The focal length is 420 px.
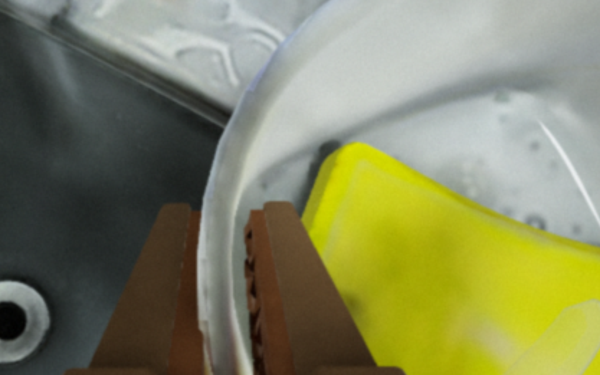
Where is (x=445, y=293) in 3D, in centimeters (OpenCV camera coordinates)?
(3.3, 2.6, 11.0)

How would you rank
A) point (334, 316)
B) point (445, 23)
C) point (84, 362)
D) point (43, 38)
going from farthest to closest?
point (84, 362) > point (43, 38) > point (445, 23) > point (334, 316)

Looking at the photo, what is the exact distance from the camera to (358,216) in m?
0.106

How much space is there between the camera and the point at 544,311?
0.380ft

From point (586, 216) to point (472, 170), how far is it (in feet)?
0.120

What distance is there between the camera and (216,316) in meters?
0.039

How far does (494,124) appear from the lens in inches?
5.67

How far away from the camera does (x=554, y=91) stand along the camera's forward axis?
0.141 meters

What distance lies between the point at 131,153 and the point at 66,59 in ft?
0.244

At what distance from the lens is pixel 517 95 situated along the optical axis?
0.144 meters

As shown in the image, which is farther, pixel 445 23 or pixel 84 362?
pixel 84 362

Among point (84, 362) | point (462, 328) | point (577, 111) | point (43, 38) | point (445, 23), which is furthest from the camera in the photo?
point (84, 362)

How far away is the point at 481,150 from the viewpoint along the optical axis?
0.142 m

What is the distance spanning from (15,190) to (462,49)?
27.4 cm

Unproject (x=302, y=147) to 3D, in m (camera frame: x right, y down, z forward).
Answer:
(-0.001, -0.011, 0.121)

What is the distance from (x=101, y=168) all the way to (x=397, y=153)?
0.641 feet

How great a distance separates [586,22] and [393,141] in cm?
4.9

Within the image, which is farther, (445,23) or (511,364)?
(511,364)

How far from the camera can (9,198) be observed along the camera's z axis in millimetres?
253

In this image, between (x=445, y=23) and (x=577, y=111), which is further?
(x=577, y=111)

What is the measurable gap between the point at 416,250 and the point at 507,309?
0.026 m

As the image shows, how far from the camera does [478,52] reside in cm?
11.2

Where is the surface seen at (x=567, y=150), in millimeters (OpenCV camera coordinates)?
(76, -11, 147)
